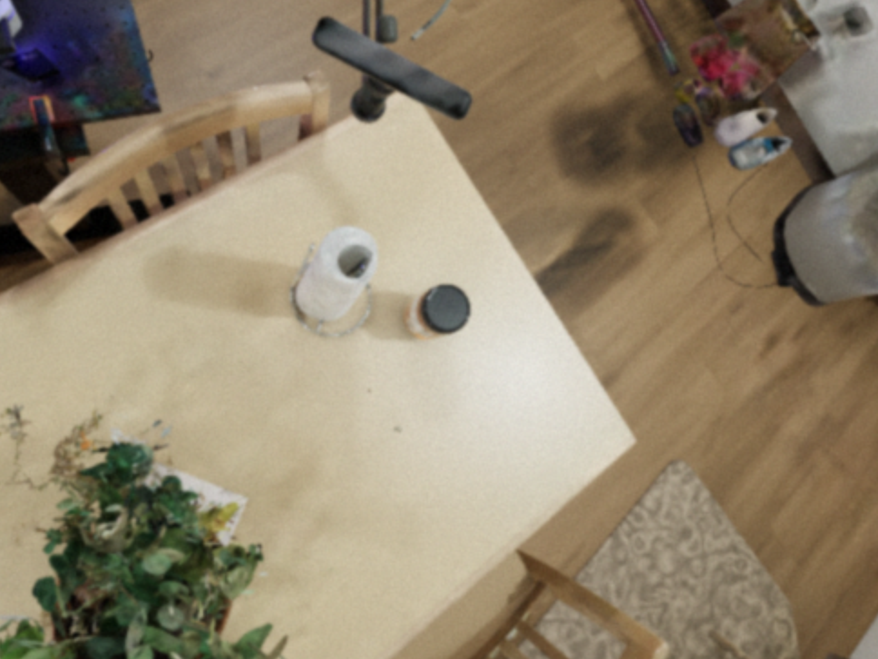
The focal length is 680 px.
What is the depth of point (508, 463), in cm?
112.8
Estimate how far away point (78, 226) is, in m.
1.543
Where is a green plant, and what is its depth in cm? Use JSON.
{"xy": [146, 603], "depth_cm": 78.5}
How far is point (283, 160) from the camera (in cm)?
109.7
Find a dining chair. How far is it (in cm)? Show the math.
Pixel: (78, 195)
Edges: (25, 234), (326, 79)
Span in the image = sqrt((326 - 25)**2 + (234 - 79)**2) = 339 px
True span ~ 46.0 cm
Distance = focal length * true span / span in the image = 680 * 46.0 / 339 = 92.3 cm
